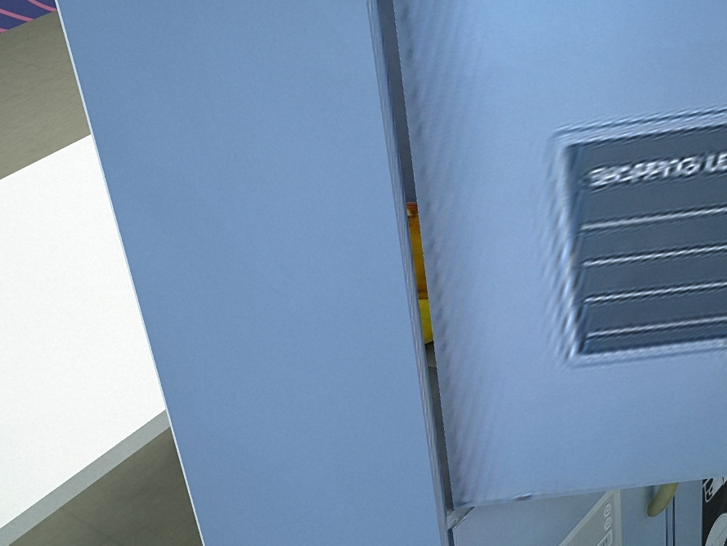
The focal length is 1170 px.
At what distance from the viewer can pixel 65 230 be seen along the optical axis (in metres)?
1.781

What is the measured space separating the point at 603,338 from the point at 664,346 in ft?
0.109

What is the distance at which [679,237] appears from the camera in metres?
0.587

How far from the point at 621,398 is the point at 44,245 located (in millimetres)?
1272

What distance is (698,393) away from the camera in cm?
63.7

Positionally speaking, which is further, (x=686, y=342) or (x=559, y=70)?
(x=686, y=342)

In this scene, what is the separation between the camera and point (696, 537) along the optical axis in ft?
3.291

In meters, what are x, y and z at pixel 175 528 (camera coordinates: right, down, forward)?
(-0.335, 0.454, 2.092)

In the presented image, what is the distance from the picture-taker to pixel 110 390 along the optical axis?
1398 mm

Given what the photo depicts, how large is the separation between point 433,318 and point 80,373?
3.010 ft

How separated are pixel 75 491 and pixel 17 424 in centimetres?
13.9

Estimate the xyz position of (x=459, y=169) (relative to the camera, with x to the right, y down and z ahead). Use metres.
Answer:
(0.046, -0.050, 0.566)

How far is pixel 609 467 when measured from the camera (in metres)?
0.661

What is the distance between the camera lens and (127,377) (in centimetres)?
141.5

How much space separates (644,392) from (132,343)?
0.955 metres

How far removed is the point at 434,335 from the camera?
2.014 ft

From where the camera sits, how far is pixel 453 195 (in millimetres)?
572

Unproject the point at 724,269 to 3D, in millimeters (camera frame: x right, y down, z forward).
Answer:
(184, -2, 597)

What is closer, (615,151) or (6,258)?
(615,151)

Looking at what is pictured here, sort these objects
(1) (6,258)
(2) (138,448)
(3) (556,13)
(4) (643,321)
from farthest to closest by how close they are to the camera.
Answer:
(1) (6,258), (2) (138,448), (4) (643,321), (3) (556,13)

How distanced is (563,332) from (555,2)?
178 mm

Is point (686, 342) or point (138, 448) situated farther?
point (138, 448)

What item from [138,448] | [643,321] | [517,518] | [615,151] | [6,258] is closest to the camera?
[615,151]
